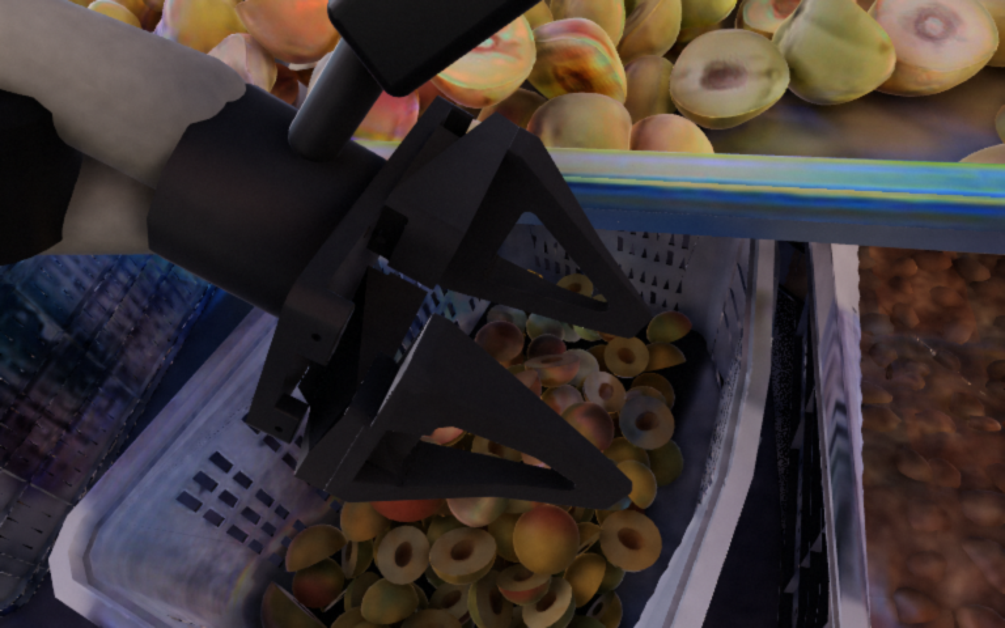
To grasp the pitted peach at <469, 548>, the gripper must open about 5.5 cm.
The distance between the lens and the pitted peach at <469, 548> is 52.6 cm.
